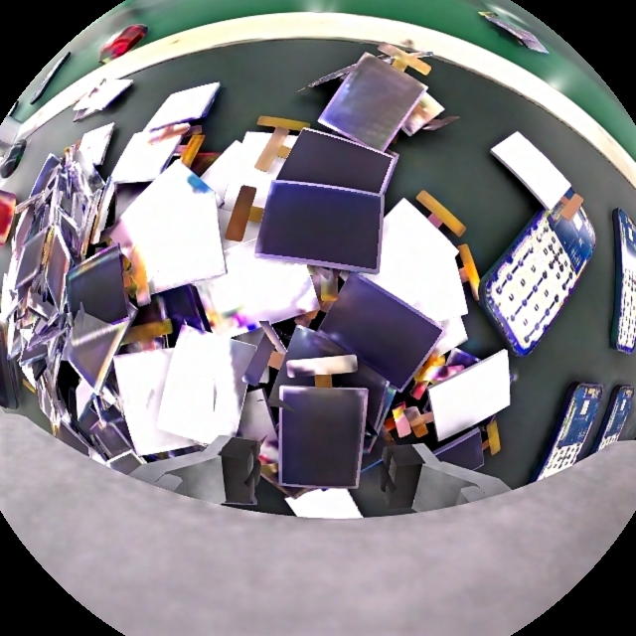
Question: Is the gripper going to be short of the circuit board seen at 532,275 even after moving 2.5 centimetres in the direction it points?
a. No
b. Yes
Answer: a

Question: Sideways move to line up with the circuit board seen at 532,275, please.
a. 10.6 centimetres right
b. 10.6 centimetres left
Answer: a

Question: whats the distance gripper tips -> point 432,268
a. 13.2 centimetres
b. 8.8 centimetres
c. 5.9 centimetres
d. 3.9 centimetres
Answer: b

